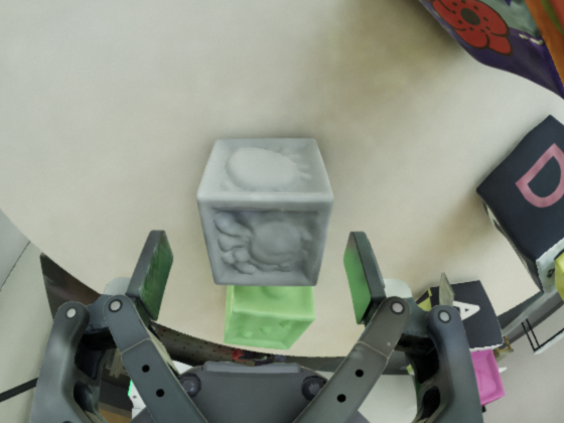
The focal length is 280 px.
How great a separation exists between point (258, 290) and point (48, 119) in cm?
17.6

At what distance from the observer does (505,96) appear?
0.131 meters

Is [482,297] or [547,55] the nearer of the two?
[547,55]

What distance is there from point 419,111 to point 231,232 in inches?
4.76

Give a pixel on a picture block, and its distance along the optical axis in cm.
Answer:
[546, 163], 12.6 cm

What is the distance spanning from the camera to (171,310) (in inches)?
10.45

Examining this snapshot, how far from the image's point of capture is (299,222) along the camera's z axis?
0.117 m

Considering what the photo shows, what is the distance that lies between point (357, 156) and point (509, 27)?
11.0 centimetres

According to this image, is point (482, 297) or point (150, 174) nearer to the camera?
point (150, 174)

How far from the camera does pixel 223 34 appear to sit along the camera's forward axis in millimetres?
112

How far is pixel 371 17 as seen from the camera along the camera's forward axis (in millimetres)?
108

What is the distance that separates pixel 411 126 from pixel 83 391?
0.204m

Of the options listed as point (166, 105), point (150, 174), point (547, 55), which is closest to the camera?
point (547, 55)

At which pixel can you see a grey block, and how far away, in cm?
[243, 215], 11.6 cm

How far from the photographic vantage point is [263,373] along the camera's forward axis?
0.076m

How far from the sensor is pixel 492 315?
0.220 metres

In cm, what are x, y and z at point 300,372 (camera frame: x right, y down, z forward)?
(0.6, 5.0, 7.8)

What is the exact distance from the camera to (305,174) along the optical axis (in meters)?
0.124

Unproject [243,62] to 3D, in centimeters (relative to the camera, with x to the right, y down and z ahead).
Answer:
(-1.8, -7.1, 12.2)
